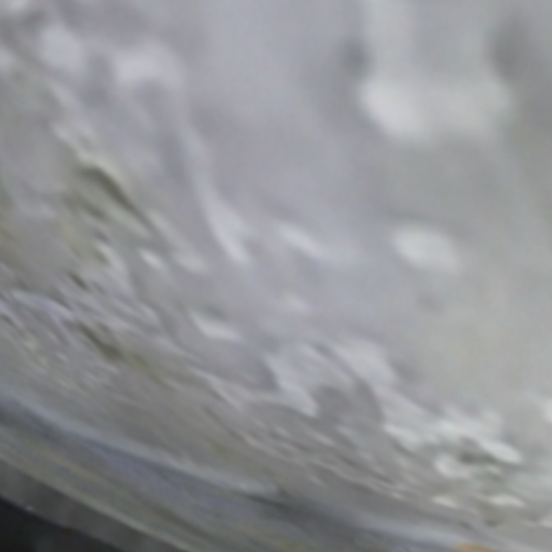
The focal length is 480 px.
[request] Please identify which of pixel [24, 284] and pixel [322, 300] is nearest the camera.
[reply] pixel [322, 300]
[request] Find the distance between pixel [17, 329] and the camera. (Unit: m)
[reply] around 0.122 m
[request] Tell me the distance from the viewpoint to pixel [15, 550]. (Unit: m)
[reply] around 0.115 m
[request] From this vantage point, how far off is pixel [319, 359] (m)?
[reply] around 0.071 m
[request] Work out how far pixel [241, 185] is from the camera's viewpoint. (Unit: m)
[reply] around 0.051 m
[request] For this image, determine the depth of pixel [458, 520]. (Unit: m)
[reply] around 0.102 m
